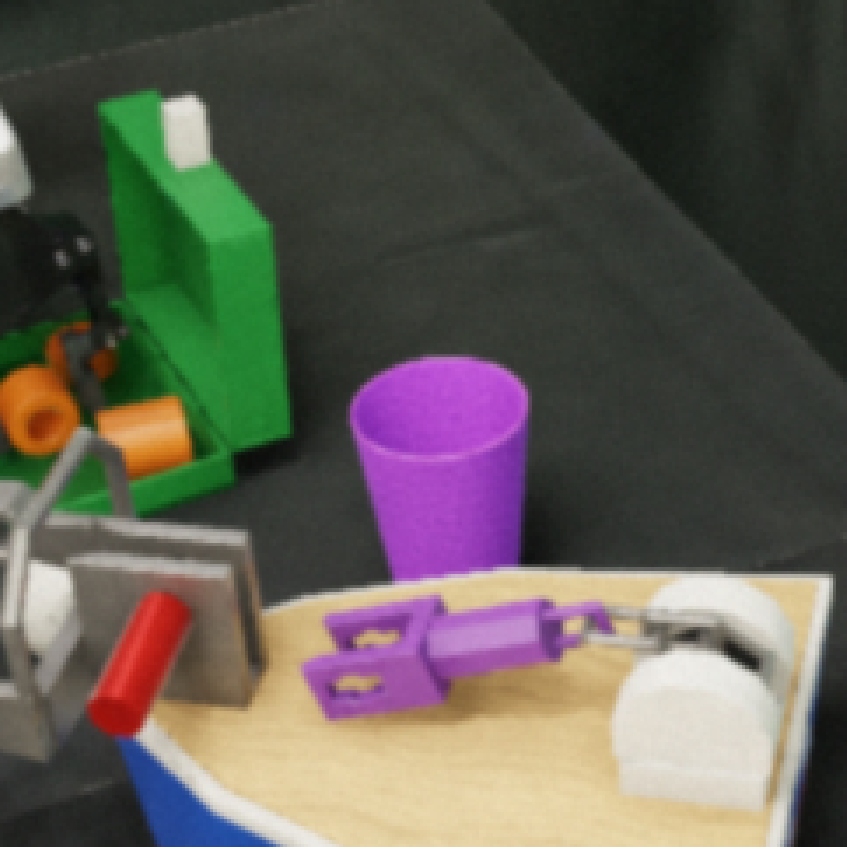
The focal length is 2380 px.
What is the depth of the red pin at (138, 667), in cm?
72.0
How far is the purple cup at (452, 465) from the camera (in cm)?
82.3
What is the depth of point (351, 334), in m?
1.041
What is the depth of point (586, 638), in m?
0.665
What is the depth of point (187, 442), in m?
0.942
